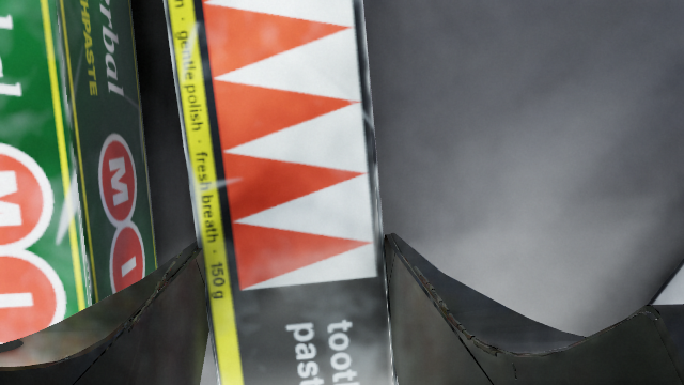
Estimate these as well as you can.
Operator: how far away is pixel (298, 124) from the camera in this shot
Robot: 132 mm
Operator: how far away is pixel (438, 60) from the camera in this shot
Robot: 169 mm
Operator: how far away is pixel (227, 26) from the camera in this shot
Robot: 128 mm
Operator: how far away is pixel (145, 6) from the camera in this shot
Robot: 165 mm
